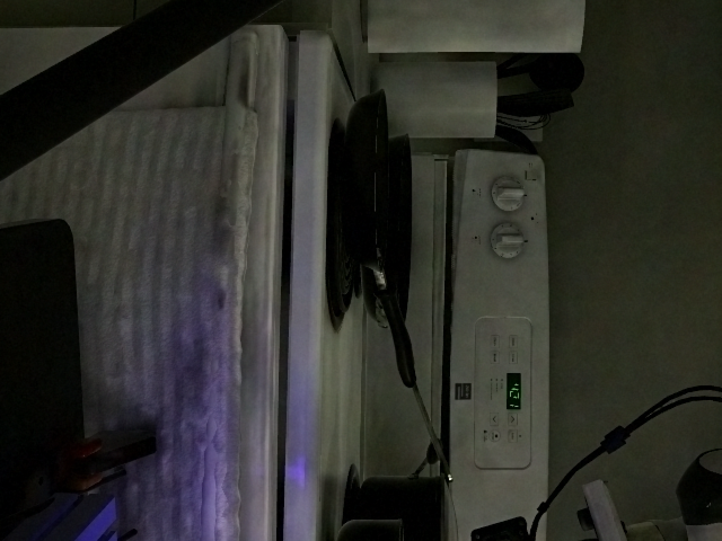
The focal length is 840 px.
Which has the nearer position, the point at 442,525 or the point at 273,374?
the point at 273,374

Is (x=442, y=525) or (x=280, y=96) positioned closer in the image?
(x=280, y=96)

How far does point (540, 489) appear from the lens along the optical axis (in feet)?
4.248

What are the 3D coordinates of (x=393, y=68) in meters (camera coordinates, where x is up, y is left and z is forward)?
(0.307, -0.049, 1.274)

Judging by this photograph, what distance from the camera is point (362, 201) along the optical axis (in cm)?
84.6

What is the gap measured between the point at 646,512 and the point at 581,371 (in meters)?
0.251

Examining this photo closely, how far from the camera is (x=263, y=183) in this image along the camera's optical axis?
0.765 meters

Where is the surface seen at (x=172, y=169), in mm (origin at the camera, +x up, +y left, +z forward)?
(89, 166, 738)

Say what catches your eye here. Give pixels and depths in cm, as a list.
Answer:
- black frying pan [370,247]: 87.3 cm
- stove knob [513,197]: 130.2 cm

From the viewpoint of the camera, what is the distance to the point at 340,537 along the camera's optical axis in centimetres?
83.3

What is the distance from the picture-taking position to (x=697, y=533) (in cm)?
73.5

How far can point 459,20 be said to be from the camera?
1.096 metres

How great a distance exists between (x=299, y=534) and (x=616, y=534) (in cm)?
28.7

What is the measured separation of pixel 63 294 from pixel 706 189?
1125 mm

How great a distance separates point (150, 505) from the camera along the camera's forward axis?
2.306 feet

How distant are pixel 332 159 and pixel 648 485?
85.4 centimetres

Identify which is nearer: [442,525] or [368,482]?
[442,525]

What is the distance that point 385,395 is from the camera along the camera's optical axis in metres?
1.305
